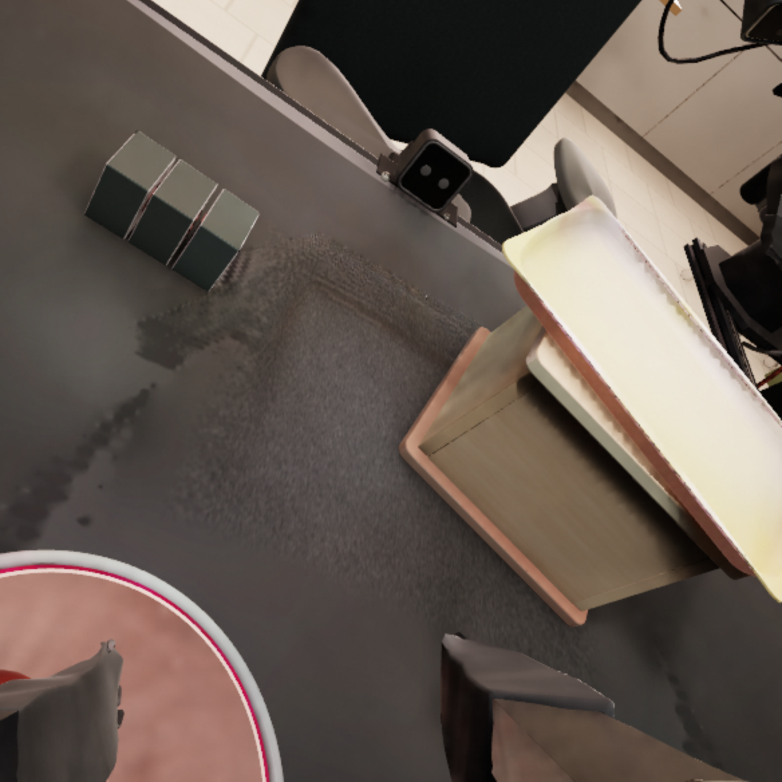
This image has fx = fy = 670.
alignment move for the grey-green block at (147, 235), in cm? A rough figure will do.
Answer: Left: 9cm and up: 12cm
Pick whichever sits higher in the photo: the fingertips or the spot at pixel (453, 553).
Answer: The spot at pixel (453, 553)
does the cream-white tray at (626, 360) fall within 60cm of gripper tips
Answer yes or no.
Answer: Yes
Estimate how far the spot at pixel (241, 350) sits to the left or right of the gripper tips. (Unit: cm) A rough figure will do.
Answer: Left: 5cm
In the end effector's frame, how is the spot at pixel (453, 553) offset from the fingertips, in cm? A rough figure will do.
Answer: Right: 6cm, down: 4cm and forward: 26cm
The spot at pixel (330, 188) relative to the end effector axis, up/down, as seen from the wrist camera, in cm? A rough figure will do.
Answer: Up: 19cm
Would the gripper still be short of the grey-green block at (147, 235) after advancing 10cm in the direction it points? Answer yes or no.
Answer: Yes
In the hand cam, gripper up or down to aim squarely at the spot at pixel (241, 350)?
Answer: Up
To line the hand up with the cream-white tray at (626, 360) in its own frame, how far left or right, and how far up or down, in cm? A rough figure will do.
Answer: Right: 15cm and up: 6cm
